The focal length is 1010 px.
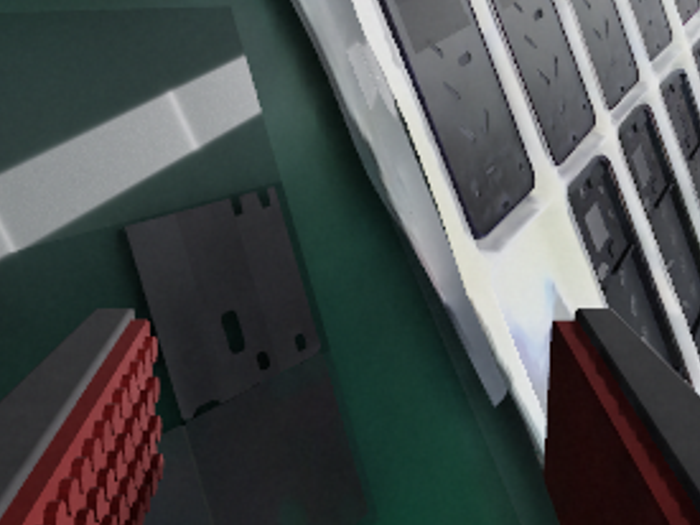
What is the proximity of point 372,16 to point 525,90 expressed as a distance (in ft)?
0.43

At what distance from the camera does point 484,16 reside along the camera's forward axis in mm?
467

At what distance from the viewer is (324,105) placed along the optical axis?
1.274ft

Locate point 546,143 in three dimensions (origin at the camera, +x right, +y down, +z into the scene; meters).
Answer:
(0.095, -0.057, 0.489)

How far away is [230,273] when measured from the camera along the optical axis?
324mm

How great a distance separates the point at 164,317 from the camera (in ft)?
0.98

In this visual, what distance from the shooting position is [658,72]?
657 millimetres

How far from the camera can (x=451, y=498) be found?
0.41 metres

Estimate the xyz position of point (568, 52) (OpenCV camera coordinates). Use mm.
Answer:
(119, -114, 545)

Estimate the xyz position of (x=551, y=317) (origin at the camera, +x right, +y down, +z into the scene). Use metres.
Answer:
(0.096, 0.026, 0.482)

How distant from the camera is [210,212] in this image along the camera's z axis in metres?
0.32

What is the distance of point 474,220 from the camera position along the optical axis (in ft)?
1.39

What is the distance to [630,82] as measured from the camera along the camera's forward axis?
2.020 ft
